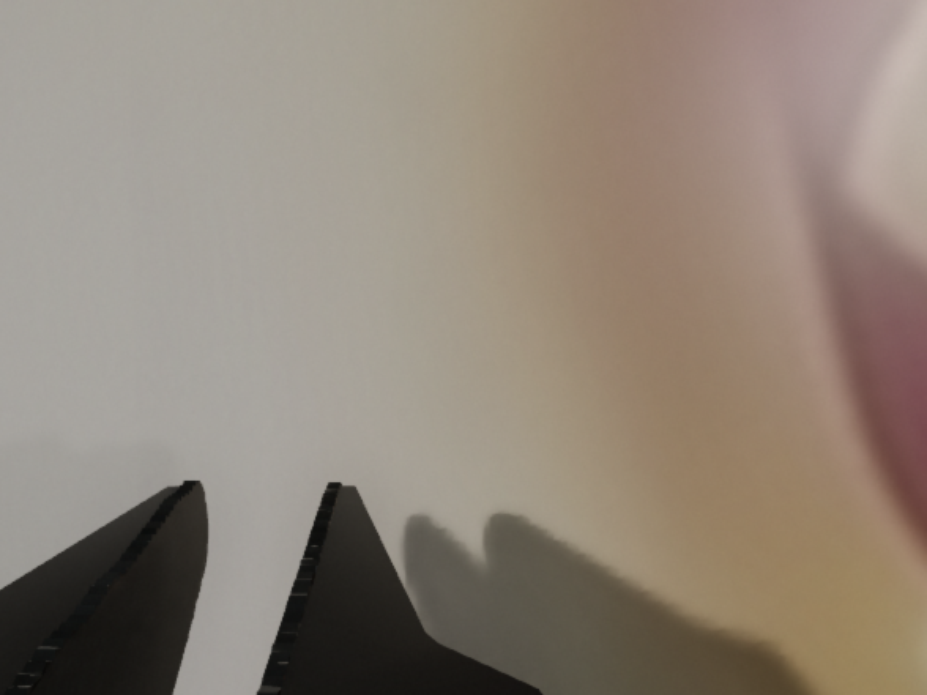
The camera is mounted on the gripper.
[request] For alignment with the spot at (x=869, y=136), how should the TCP move across and up or down in its own frame in centimeters? Just the number. Use signs: + is right and down.
[reply] [5.0, -2.8]
[request] left or right to line up w/ the spot at (x=115, y=182)?
[reply] left
[request] What's the distance from the claw tips to the spot at (x=271, y=13) in centimeters? Just the number.
[reply] 6.1
[request] if the hand moves 2 centimeters straight ahead, does it still fall short of the spot at (x=115, y=182)
[reply] yes
